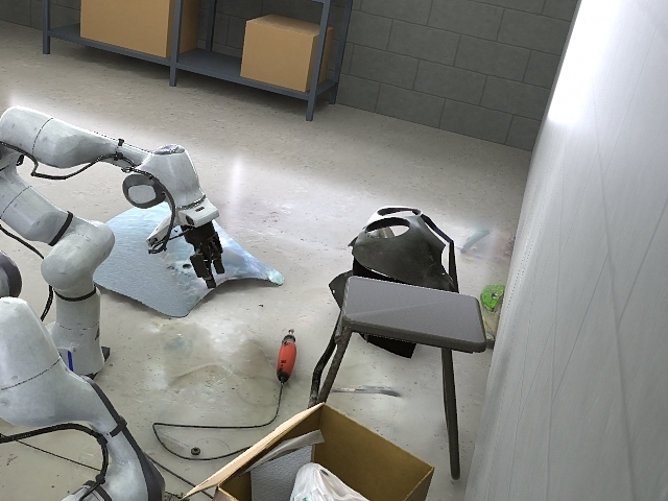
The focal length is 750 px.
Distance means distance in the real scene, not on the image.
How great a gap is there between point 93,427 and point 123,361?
3.156 ft

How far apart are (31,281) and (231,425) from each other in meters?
0.90

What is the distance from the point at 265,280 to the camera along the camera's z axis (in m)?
2.61

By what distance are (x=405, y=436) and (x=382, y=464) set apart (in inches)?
17.42

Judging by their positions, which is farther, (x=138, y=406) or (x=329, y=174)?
(x=329, y=174)

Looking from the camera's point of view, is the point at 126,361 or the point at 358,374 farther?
the point at 358,374

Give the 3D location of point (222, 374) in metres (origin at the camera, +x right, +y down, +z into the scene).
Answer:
(-0.315, 0.351, 2.129)

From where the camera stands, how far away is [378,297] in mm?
1824

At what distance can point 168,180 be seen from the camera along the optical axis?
1.71 metres

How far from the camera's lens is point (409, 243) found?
237.2 cm

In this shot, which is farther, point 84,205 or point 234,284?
point 84,205

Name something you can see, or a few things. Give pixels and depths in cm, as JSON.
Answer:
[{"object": "dark curved shell", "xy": [400, 258], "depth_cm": 233.7}]

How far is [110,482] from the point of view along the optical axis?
1.16 meters

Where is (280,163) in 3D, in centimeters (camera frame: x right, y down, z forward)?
(-26.8, -43.5, 374.8)

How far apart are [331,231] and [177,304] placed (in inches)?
36.31

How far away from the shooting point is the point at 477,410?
2.18 meters

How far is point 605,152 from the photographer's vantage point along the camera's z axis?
1016mm

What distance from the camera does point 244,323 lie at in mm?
2386
